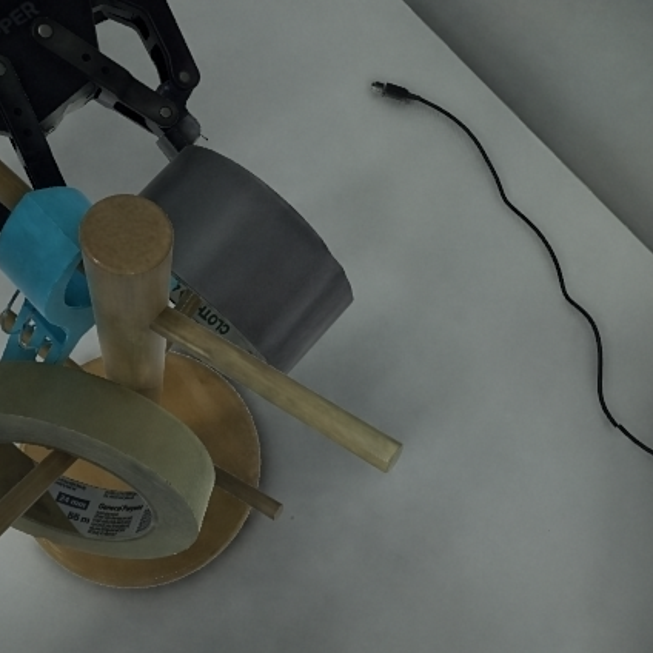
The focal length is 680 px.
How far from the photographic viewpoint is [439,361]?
0.568 m

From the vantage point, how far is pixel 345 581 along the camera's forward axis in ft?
1.605

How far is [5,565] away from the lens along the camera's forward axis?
17.41 inches

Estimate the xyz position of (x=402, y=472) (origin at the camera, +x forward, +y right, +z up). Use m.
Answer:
(0.527, 0.058, -0.112)

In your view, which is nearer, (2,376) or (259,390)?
(259,390)

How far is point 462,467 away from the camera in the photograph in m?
0.540

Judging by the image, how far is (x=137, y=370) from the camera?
238 millimetres

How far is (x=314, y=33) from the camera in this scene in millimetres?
662

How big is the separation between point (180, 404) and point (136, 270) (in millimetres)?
338

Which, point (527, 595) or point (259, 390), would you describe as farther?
point (527, 595)

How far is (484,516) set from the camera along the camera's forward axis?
53.0cm

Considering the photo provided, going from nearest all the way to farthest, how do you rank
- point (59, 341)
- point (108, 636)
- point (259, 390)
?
point (259, 390) < point (59, 341) < point (108, 636)

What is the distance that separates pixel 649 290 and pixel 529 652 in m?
0.344

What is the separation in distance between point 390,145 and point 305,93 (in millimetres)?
93

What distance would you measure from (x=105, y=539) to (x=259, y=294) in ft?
0.457

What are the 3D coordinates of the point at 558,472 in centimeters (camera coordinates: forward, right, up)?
(55.8, 18.8, -11.8)

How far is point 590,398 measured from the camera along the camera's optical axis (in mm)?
590
